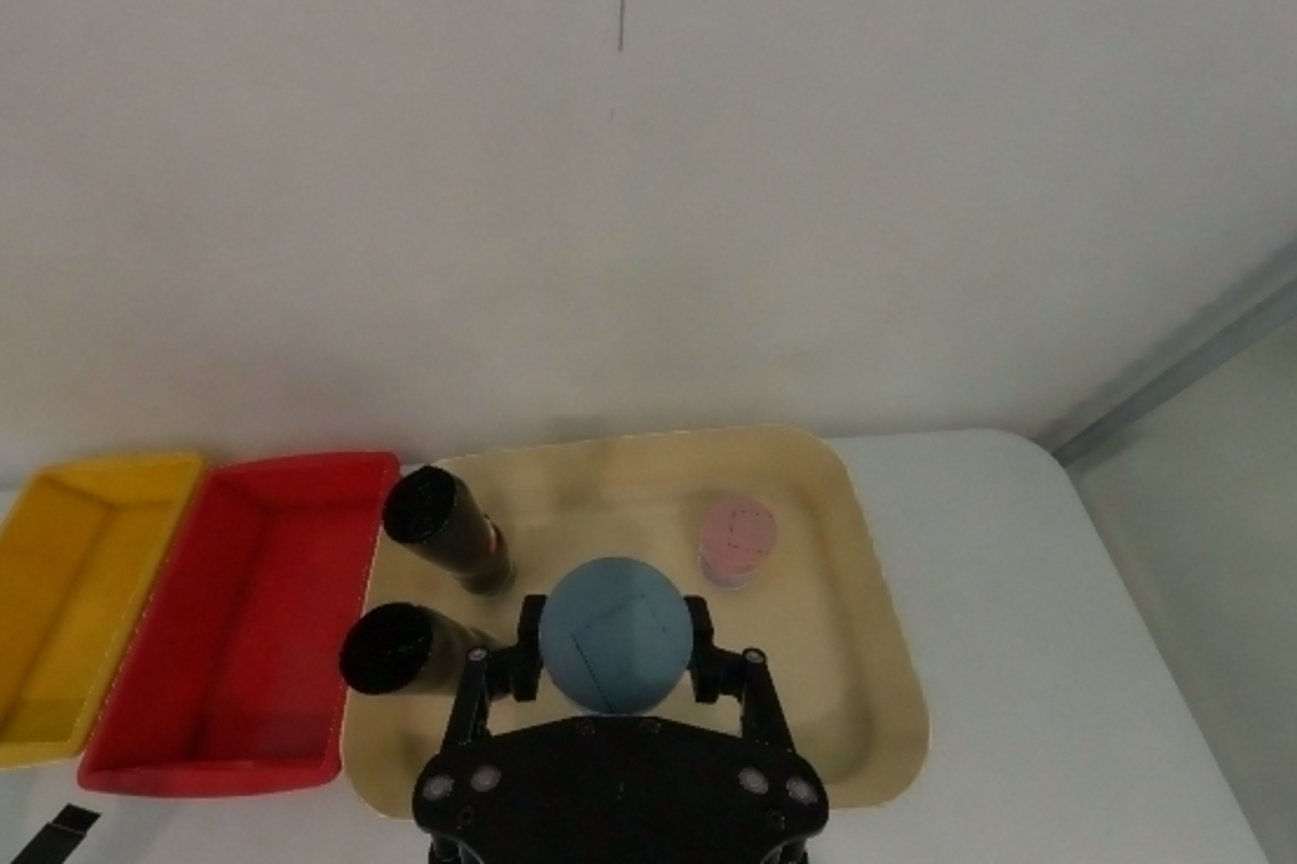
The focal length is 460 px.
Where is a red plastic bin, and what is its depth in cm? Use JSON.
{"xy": [209, 708], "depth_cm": 38.2}
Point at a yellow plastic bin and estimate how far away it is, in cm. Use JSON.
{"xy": [36, 626], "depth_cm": 42.2}
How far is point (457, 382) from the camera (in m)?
0.368
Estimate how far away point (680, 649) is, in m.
0.144
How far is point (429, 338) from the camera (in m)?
0.325
